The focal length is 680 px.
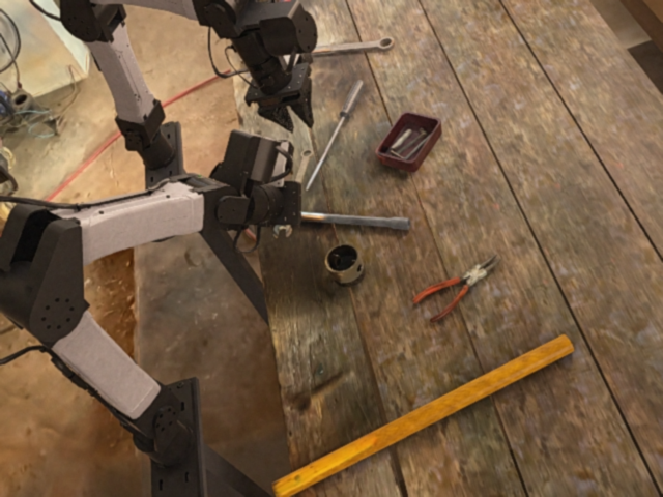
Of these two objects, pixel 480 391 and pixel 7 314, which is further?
pixel 480 391

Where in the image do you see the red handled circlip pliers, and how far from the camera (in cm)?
(479, 273), 101.8 cm

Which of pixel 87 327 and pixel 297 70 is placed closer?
pixel 87 327

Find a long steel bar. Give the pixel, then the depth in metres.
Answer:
[401,223], 1.103 metres

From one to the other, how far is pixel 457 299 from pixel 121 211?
1.641ft

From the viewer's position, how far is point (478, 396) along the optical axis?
35.45 inches

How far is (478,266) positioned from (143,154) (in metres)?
0.70

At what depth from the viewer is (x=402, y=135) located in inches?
48.59

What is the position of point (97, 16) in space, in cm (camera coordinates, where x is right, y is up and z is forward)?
(-35.7, 35.5, 103.8)

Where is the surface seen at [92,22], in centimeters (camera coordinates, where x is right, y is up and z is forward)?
(-36.1, 34.2, 102.9)

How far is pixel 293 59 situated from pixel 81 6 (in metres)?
0.33

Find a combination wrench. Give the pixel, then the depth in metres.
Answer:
[348,46], 1.420 metres

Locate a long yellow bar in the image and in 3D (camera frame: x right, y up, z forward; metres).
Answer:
(502, 378), at (0.227, -0.172, 0.900)

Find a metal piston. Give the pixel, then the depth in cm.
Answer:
[348,256], 109.9 cm

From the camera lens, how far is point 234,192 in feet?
2.88

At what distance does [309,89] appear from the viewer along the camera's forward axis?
1.09 metres

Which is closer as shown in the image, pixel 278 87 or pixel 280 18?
pixel 280 18

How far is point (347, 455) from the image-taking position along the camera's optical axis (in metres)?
0.90

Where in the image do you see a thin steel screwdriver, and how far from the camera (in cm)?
(357, 93), 131.0 cm

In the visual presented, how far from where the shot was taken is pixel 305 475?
899 millimetres

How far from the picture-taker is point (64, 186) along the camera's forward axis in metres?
2.73

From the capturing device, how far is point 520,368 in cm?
90.0

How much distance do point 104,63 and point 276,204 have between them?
417 mm
